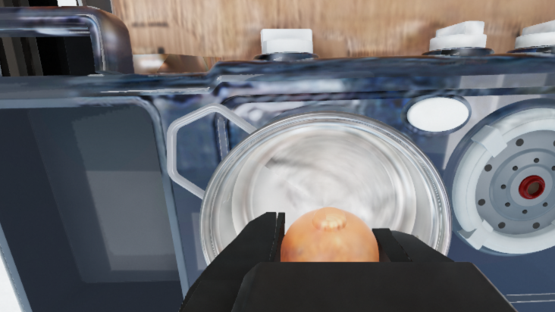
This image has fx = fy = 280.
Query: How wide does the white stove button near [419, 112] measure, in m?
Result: 0.017 meters
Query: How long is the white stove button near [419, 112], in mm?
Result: 30 millimeters
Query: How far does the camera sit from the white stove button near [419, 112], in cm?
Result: 14.0 centimeters
